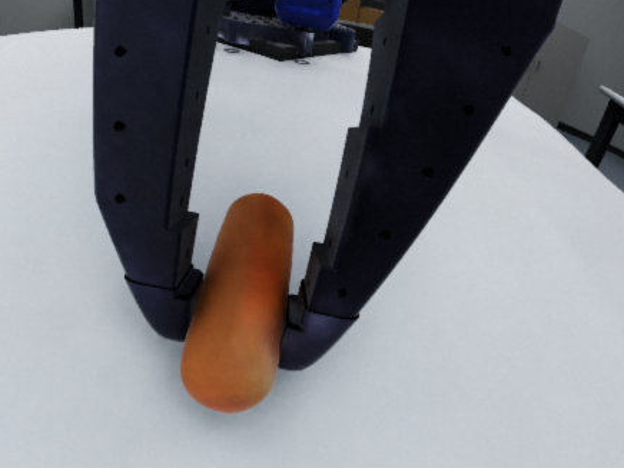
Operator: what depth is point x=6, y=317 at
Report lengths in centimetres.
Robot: Roughly 6.6 cm
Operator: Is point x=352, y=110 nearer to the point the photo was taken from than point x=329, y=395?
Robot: No
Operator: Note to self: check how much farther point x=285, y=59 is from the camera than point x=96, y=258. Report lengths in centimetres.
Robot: Roughly 15.9 cm
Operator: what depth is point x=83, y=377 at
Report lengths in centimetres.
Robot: Roughly 6.2 cm
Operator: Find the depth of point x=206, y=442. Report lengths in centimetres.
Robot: Roughly 5.9 cm
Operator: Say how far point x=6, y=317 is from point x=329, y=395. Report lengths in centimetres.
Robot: Roughly 6.9 cm
